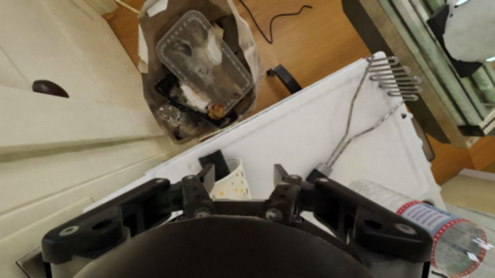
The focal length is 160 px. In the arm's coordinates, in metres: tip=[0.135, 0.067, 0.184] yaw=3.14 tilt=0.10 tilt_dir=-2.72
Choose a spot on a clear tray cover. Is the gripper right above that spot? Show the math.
Clear tray cover: pixel (202, 85)
Going straight down, the gripper lands at: (239, 153)
Error right in the picture ≈ -0.098 m
Error up in the picture ≈ 0.169 m
Picture right, in the arm's axes = (cos(yaw), sin(yaw)) = (cos(3.14), sin(3.14)) = (-1.000, 0.002)
Picture up, in the arm's axes = (-sin(yaw), cos(yaw)) = (-0.002, -1.000)
Move = error right × picture right + error up × picture up = -0.098 × (-1.000, 0.002) + 0.169 × (-0.002, -1.000) = (0.098, -0.169) m
Target = tip + move = (0.135, 0.067) + (0.098, -0.169) = (0.233, -0.102) m
Distance to move = √(0.098² + (-0.169)²) = 0.195 m
Lined up (within 0.02 m)? 0.195 ≥ 0.02, so no
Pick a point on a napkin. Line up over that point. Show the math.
Napkin: pixel (187, 97)
Going straight down, the gripper lands at: (239, 153)
Error right in the picture ≈ -0.135 m
Error up in the picture ≈ 0.129 m
Picture right, in the arm's axes = (cos(yaw), sin(yaw)) = (cos(3.14), sin(3.14)) = (-1.000, 0.002)
Picture up, in the arm's axes = (-sin(yaw), cos(yaw)) = (-0.002, -1.000)
Move = error right × picture right + error up × picture up = -0.135 × (-1.000, 0.002) + 0.129 × (-0.002, -1.000) = (0.135, -0.129) m
Target = tip + move = (0.135, 0.067) + (0.135, -0.129) = (0.270, -0.062) m
Distance to move = √(0.135² + (-0.129)²) = 0.187 m
Lined up before moving (within 0.02 m)? 0.187 ≥ 0.02, so no
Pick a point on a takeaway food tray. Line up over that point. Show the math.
Takeaway food tray: pixel (162, 84)
Going straight down, the gripper lands at: (239, 153)
Error right in the picture ≈ -0.191 m
Error up in the picture ≈ 0.156 m
Picture right, in the arm's axes = (cos(yaw), sin(yaw)) = (cos(3.14), sin(3.14)) = (-1.000, 0.002)
Picture up, in the arm's axes = (-sin(yaw), cos(yaw)) = (-0.002, -1.000)
Move = error right × picture right + error up × picture up = -0.191 × (-1.000, 0.002) + 0.156 × (-0.002, -1.000) = (0.191, -0.156) m
Target = tip + move = (0.135, 0.067) + (0.191, -0.156) = (0.326, -0.089) m
Distance to move = √(0.191² + (-0.156)²) = 0.247 m
Lined up before moving (within 0.02 m)? 0.247 ≥ 0.02, so no
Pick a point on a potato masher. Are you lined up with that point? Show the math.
Potato masher: pixel (327, 170)
Going straight down, the gripper lands at: (239, 153)
Error right in the picture ≈ 0.142 m
Error up in the picture ≈ -0.025 m
Picture right, in the arm's axes = (cos(yaw), sin(yaw)) = (cos(3.14), sin(3.14)) = (-1.000, 0.002)
Picture up, in the arm's axes = (-sin(yaw), cos(yaw)) = (-0.002, -1.000)
Move = error right × picture right + error up × picture up = 0.142 × (-1.000, 0.002) + (-0.025) × (-0.002, -1.000) = (-0.142, 0.025) m
Target = tip + move = (0.135, 0.067) + (-0.142, 0.025) = (-0.007, 0.092) m
Distance to move = √((-0.142)² + 0.025²) = 0.144 m
Lined up (within 0.02 m)? 0.144 ≥ 0.02, so no
